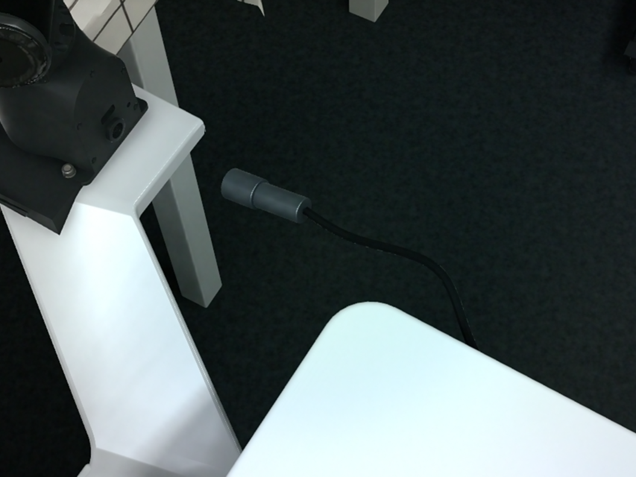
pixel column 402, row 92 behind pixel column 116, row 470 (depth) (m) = 0.99
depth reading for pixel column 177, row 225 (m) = 1.33
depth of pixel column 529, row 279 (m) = 1.54
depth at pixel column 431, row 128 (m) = 1.67
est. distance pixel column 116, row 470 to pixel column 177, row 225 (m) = 0.64
